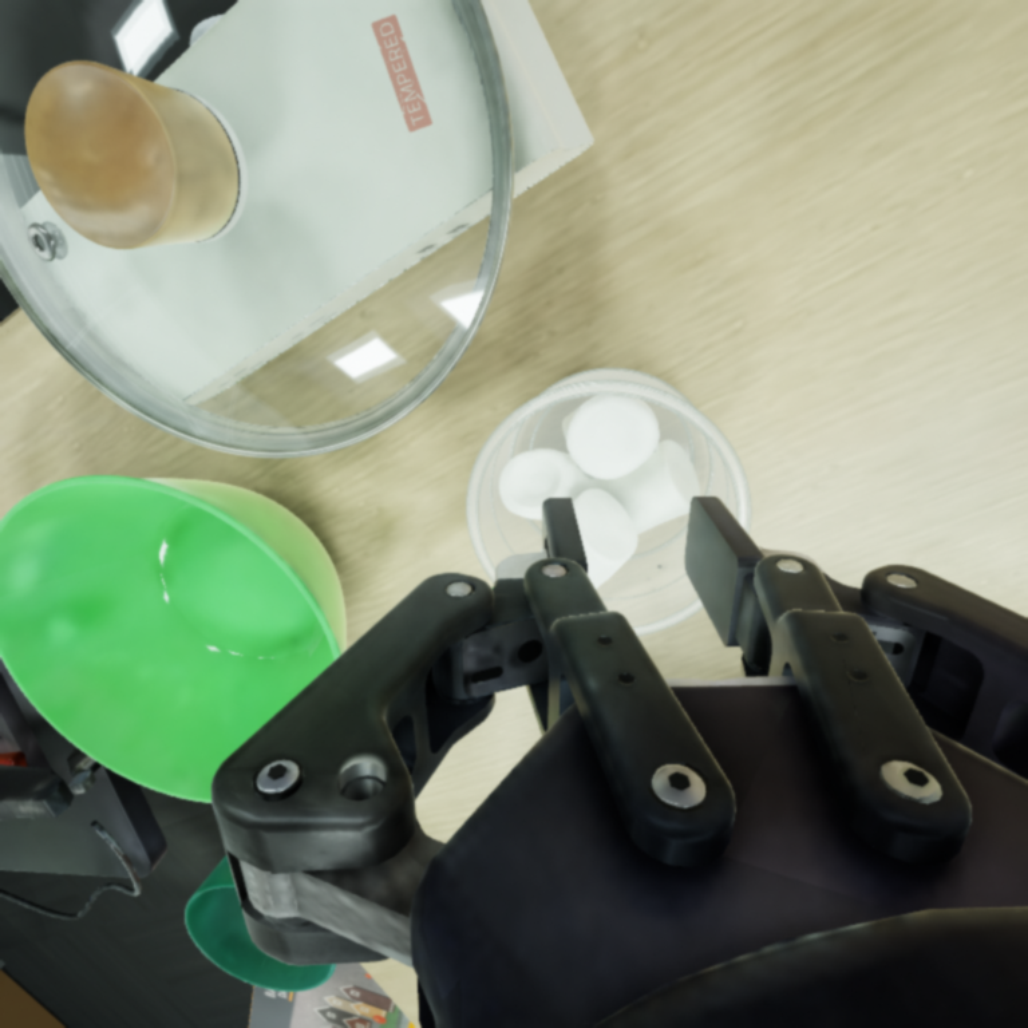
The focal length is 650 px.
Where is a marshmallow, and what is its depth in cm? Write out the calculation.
Location: (617, 420)
Endpoints: (582, 405), (641, 464)
Apparent size = sqrt((641 - 582)^2 + (464 - 405)^2) = 83 px
Real size: about 2.6 cm
Depth = focal length * real size / apparent size = 650 * 2.6 / 83 = 20.4 cm
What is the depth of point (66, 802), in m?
0.380
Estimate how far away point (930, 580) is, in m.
0.118
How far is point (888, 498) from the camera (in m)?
0.255
